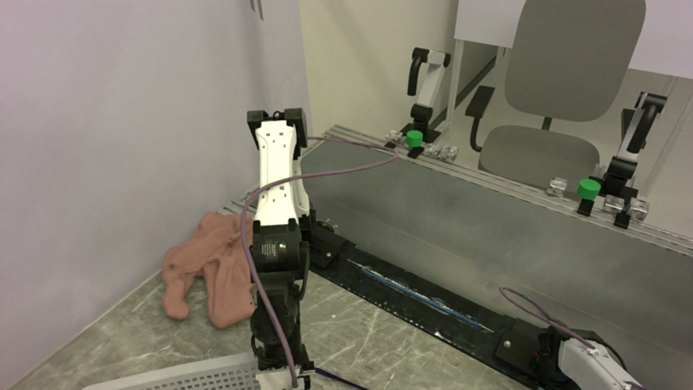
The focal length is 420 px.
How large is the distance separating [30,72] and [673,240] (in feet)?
4.73

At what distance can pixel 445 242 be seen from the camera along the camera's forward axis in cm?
106.7

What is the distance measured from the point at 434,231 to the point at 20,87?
0.92 meters

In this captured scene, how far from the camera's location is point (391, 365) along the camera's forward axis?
2.697ft

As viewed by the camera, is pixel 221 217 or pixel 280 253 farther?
pixel 221 217

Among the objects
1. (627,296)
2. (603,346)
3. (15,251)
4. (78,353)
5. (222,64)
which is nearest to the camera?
(603,346)

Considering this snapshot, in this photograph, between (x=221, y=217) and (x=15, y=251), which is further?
(x=221, y=217)

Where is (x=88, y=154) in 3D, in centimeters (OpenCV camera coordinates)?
(-51.4, -8.0, 83.4)

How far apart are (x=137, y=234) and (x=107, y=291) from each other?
0.474 feet

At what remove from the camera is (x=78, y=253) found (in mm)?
883

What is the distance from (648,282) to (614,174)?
1.097 feet

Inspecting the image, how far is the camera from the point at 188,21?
92.8 centimetres

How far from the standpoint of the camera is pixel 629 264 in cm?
99.4

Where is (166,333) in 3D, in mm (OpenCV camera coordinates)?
(-384, 295, 893)

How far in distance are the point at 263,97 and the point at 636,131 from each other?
3.159ft

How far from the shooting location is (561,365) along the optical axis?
666 mm

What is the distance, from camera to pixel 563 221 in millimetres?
1115

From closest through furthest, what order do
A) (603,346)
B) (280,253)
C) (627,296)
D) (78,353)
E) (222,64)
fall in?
(280,253)
(603,346)
(78,353)
(627,296)
(222,64)

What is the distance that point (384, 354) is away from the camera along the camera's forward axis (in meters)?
0.84

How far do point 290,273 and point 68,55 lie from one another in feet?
1.86

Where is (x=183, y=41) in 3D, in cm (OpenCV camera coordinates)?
(-36.4, -34.1, 93.2)

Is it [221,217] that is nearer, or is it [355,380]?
[355,380]

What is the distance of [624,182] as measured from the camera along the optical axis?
3.801ft
